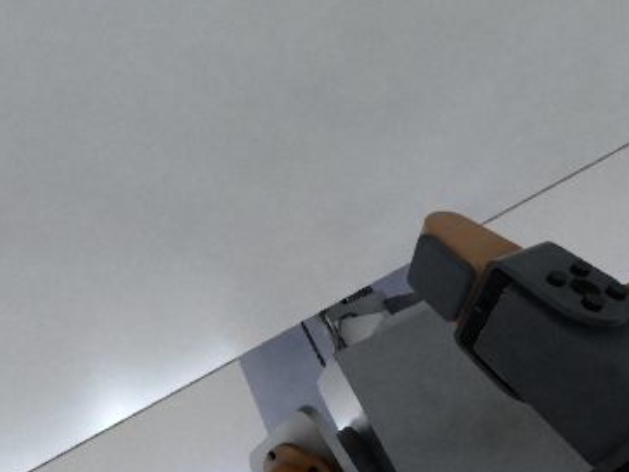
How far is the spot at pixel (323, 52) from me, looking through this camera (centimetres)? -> Depth: 14.9 centimetres.
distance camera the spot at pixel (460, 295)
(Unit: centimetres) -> The depth is 10.9 centimetres.
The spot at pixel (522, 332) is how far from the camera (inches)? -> Around 3.8 inches.
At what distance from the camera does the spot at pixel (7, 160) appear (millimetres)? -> Estimated at 114 millimetres.
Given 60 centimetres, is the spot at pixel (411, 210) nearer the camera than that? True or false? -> True.
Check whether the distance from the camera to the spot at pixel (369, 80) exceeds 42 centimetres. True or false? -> False.
